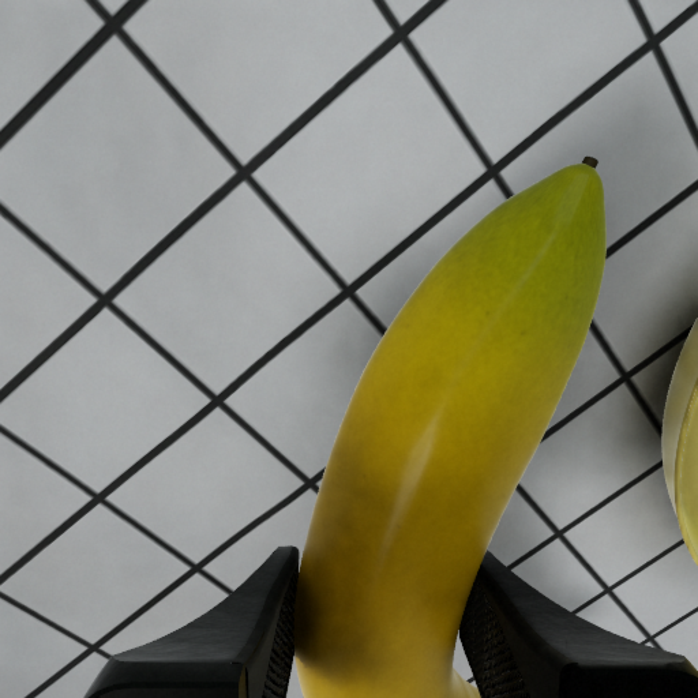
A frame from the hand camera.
| depth reading for point (344, 184) | 13.5 centimetres. |
| depth at point (142, 619) | 18.2 centimetres. |
| point (547, 338) → point (634, 421) length | 10.5 centimetres. |
| depth reading for point (291, 52) | 12.2 centimetres. |
| estimated 3D distance, point (291, 52) to point (344, 184) | 3.1 centimetres. |
| camera range to point (123, 450) | 15.6 centimetres. |
| depth at point (198, 360) | 14.8 centimetres. |
| point (634, 421) depth from viewpoint | 17.7 centimetres. |
